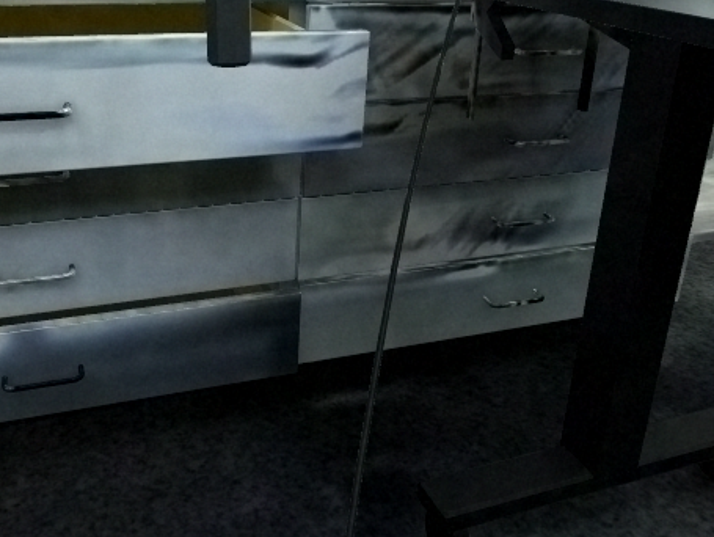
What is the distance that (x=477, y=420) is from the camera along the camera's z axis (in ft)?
4.327

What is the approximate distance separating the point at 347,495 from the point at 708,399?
694 mm

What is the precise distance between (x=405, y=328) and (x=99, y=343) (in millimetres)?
505

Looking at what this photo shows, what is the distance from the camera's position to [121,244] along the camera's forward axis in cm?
102.2

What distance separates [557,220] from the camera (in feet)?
4.351

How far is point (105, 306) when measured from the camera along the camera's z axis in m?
1.278

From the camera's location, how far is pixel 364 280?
1207 mm

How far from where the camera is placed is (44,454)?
1.150 metres

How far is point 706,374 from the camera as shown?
4.905ft

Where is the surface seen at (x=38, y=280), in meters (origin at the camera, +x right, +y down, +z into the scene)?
(-0.429, 0.015, 0.964)

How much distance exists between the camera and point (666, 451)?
3.697 feet

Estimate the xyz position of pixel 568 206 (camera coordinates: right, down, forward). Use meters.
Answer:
(0.356, -0.115, 1.322)

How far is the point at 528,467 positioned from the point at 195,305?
50.3cm

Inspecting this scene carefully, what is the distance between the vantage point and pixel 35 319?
48.15 inches

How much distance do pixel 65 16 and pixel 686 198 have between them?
3.135 ft

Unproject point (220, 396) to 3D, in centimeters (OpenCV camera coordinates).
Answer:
(-24.3, 21.4, 131.1)
